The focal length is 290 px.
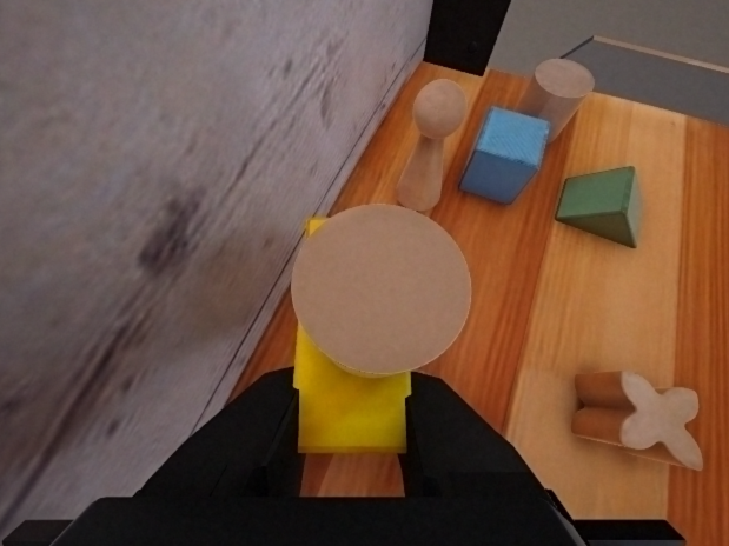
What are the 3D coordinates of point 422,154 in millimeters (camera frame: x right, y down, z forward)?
(25, -51, 128)

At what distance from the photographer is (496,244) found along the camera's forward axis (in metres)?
0.15

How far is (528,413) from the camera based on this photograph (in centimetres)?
11.9

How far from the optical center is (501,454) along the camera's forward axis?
0.05 metres

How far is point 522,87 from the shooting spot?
0.19 m

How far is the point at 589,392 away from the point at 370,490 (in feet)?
0.30

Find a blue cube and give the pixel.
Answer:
(508, 159)

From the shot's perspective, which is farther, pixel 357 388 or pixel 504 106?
pixel 504 106

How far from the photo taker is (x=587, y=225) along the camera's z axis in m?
0.15

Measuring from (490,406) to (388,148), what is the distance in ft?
0.47

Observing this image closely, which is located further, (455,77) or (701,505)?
(455,77)

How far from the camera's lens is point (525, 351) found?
12.9cm

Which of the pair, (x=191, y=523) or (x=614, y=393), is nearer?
(x=191, y=523)

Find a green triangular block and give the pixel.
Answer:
(615, 201)

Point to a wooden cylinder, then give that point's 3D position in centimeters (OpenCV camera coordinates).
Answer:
(389, 294), at (0.4, 0.3, 4.6)

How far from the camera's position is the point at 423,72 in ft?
0.64

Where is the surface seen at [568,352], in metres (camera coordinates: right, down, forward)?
(0.089, 0.035, 0.128)

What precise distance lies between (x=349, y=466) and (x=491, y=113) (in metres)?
0.17

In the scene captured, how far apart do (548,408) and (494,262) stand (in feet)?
0.22

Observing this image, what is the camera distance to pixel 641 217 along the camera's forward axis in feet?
0.50
